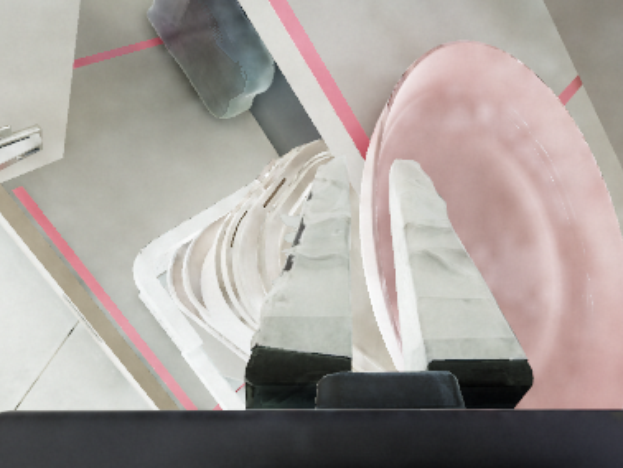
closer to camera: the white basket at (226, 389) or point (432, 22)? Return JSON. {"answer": "point (432, 22)"}
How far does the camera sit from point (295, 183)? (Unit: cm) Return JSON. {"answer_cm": 26.7}
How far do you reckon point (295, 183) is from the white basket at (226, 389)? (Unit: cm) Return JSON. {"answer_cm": 19.0}
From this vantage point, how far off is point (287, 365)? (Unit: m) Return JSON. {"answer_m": 0.067}
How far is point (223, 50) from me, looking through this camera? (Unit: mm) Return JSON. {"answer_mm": 497}
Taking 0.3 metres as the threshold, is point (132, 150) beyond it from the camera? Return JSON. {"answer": true}
